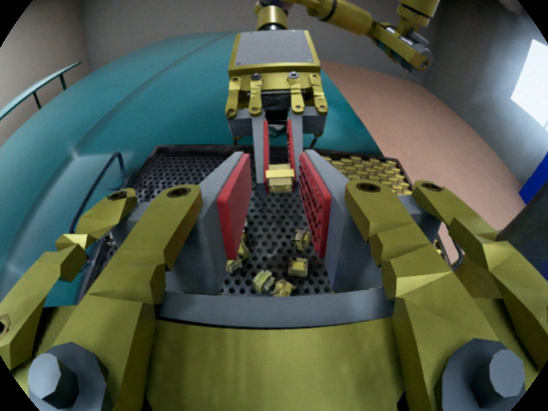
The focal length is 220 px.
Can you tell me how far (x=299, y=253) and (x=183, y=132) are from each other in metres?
0.304

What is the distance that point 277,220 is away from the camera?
243 millimetres

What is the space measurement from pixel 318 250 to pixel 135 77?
958 millimetres

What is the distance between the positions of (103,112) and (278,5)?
1.701ft

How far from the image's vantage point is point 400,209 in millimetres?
36

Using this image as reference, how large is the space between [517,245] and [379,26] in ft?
1.602

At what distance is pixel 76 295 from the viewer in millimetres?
158

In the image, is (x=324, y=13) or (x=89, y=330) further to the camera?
(x=324, y=13)

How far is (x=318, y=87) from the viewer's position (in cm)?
16.9

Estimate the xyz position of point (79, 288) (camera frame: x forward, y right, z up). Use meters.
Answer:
(0.164, -0.221, -0.096)

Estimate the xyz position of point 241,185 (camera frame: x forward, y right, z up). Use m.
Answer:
(0.079, -0.012, 0.007)

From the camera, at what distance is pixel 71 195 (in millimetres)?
246

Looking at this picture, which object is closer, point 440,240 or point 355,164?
point 440,240

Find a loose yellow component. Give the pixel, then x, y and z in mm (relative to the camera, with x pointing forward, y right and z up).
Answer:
(275,180), at (135, 1, 16)

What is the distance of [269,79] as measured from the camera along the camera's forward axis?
0.595ft

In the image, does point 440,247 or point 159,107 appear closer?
point 440,247

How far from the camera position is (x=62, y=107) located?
0.505 m

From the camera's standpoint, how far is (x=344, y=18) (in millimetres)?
291
